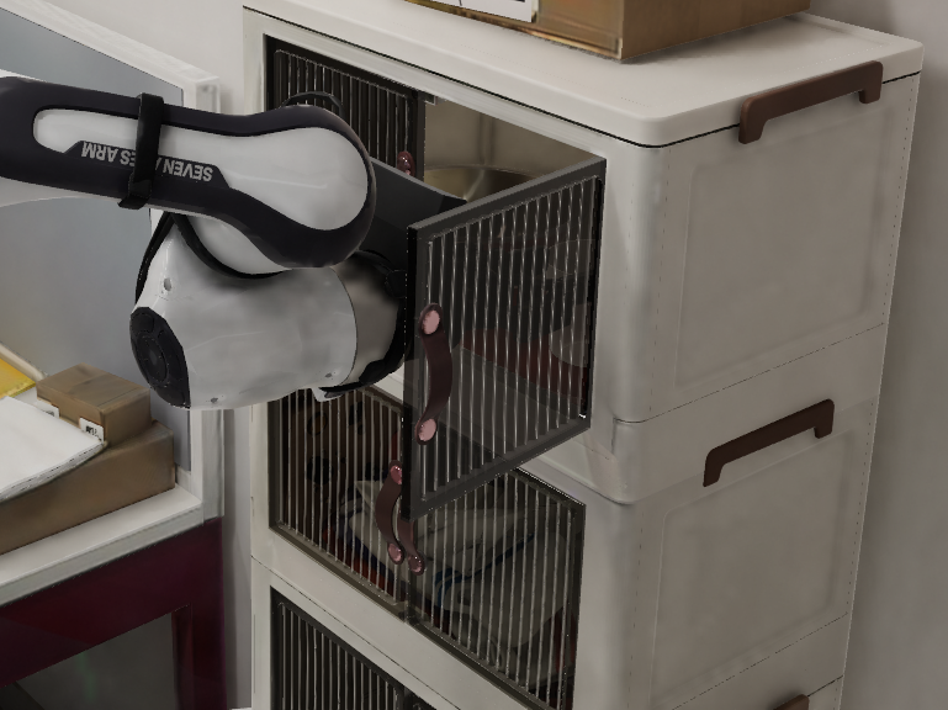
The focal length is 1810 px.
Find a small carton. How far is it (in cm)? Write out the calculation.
Position in the image: (99, 411)
Opposite edges: (35, 382), (150, 428)
Apparent span = √((150 - 35)² + (428 - 382)²) = 124 px
Real span ≈ 15.7 cm
Depth = focal length × real span / apparent span = 1810 × 15.7 / 124 = 229.2 cm
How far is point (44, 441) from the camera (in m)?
2.25
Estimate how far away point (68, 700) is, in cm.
293.8
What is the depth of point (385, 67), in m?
1.38
